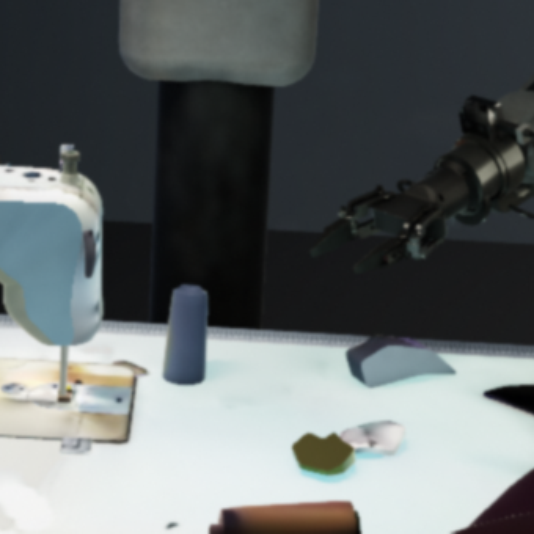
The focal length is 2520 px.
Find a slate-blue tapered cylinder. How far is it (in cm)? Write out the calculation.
Location: (182, 321)
Endpoints: (183, 384), (188, 284)
Size in pixels = √((188 - 183)² + (384 - 284)²) = 100 px
Actual size ≈ 10.1 cm
Depth = focal length × actual size / size in pixels = 2520 × 10.1 / 100 = 254.5 cm
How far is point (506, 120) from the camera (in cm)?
260.4
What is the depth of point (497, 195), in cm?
258.9
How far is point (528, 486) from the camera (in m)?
2.284
